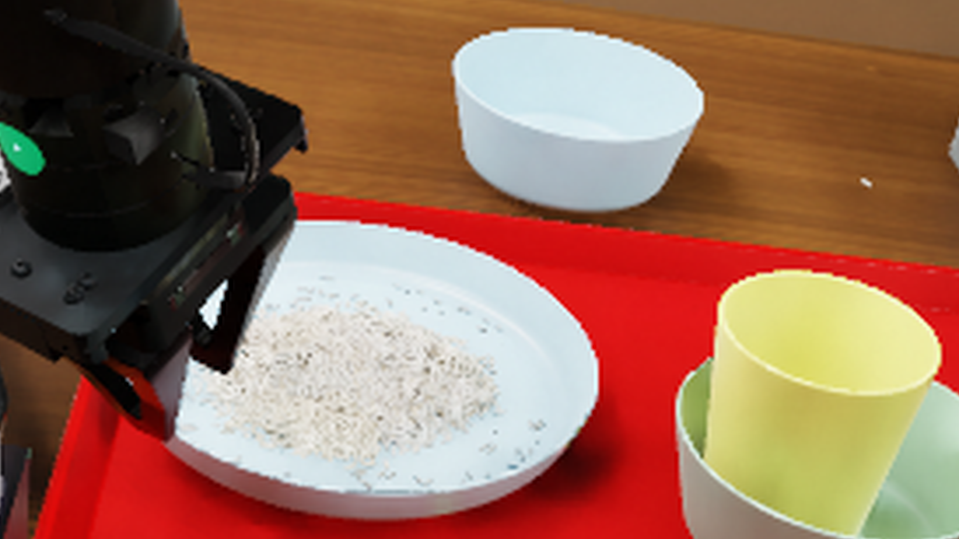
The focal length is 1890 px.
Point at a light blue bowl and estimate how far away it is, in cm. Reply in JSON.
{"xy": [519, 99], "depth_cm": 94.9}
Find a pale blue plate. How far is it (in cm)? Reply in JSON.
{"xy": [530, 320], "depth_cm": 77.2}
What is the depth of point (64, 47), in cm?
47.0
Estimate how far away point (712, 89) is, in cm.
103.0
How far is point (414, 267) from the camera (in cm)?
79.6
